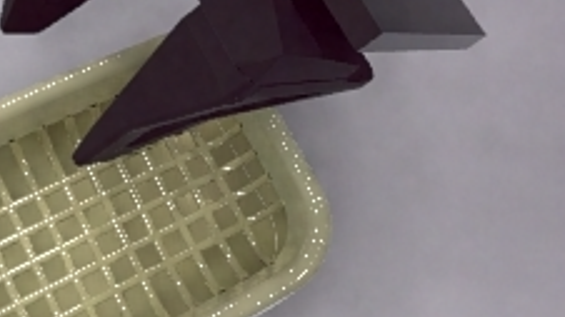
### Determine the distance from point x=551, y=103 to point x=123, y=3. Measure in cm.
15.9

### Looking at this photo, is point x=513, y=280 farther from the camera than point x=153, y=133?
yes

### What's the z-distance of point x=123, y=3 from the camera? Measure in cm.
26.0

### Give me the difference in range between point x=403, y=178 and point x=188, y=88, the first being farther. Measure in cm.
11.0

### Can you tell how far point x=551, y=103 is from the camera? Measure in cm.
28.5

